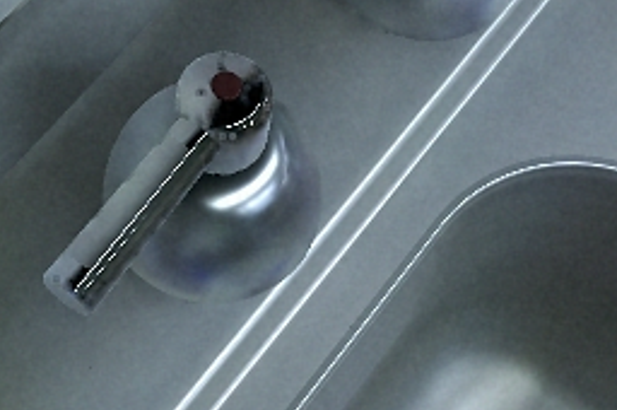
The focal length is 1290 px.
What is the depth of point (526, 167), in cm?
37.6
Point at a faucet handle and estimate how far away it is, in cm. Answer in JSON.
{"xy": [227, 133], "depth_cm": 28.8}
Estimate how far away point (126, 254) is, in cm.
27.9
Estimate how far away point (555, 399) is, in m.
0.477
